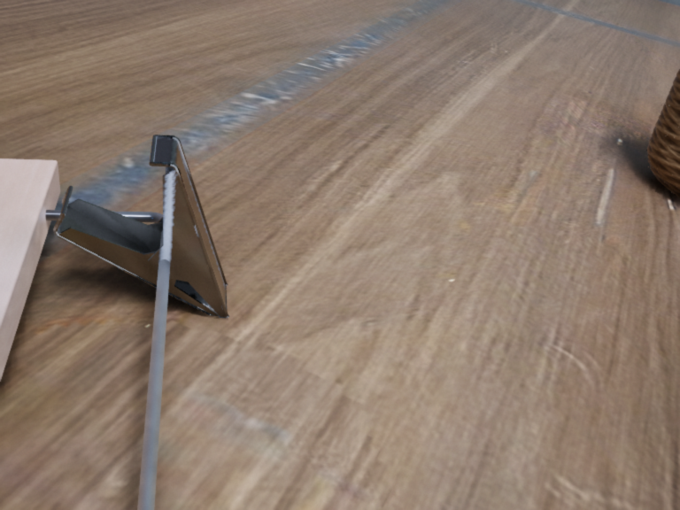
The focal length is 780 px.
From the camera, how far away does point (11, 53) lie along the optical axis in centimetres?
35.6

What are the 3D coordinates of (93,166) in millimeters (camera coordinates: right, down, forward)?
(-88, -32, 279)

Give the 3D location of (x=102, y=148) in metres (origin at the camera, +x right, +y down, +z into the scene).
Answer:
(-0.089, -0.040, 0.292)

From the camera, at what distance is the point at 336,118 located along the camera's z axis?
0.36 metres

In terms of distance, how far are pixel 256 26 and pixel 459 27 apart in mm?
171

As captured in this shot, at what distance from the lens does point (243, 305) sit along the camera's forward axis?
22.4 cm

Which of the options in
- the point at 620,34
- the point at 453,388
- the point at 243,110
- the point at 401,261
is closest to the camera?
the point at 453,388

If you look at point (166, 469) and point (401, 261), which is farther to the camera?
point (401, 261)

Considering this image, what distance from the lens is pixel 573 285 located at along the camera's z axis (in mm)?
271

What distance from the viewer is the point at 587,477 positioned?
0.624ft

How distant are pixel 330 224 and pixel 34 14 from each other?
9.35 inches

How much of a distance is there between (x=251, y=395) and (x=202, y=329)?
2.8cm

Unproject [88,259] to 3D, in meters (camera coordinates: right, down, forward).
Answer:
(-0.074, 0.001, 0.228)

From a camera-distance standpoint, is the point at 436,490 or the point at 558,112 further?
the point at 558,112

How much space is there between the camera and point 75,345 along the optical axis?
19.5 centimetres

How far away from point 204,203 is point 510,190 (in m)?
0.13

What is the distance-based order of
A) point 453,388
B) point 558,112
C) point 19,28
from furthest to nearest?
point 558,112, point 19,28, point 453,388

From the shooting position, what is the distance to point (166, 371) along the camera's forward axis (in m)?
0.19

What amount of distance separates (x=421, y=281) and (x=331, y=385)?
0.07m

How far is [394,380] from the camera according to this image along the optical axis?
8.19 inches

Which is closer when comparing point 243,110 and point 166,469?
point 166,469

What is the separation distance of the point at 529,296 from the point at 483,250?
2.9 centimetres

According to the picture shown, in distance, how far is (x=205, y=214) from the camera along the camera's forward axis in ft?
0.87
